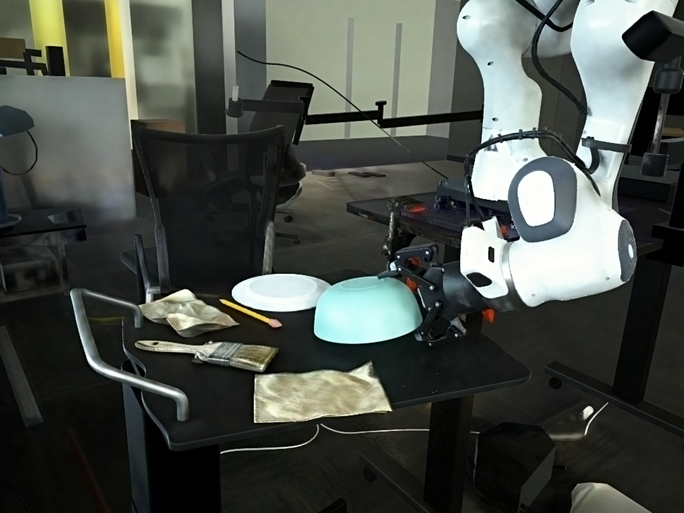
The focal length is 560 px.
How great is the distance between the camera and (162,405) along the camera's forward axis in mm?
694

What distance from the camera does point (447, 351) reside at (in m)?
0.856

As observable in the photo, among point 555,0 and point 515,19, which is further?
point 515,19

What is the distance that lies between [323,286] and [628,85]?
611mm

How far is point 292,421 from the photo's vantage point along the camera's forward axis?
2.186ft

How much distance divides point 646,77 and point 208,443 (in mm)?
697

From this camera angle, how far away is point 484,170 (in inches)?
45.71

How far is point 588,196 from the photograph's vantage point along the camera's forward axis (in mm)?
671

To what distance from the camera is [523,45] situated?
3.507 ft

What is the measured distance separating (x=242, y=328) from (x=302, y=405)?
25.4 centimetres

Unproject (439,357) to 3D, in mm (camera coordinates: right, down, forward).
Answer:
(144, 150, 834)

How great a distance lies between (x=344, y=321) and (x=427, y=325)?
121mm

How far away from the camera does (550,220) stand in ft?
2.196

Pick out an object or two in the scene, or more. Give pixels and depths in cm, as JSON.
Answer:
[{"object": "white plate", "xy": [274, 296], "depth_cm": 101.3}, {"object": "light teal bowl", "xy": [353, 316], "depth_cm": 82.0}, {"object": "beige cloth", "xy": [346, 388], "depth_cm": 73.6}, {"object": "paintbrush", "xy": [235, 355], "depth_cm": 79.5}]

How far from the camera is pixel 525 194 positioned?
69.7cm

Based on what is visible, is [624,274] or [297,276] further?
[297,276]

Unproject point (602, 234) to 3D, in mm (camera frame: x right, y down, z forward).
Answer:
(297, -26, 643)

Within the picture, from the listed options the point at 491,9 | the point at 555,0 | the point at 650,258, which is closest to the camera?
the point at 555,0
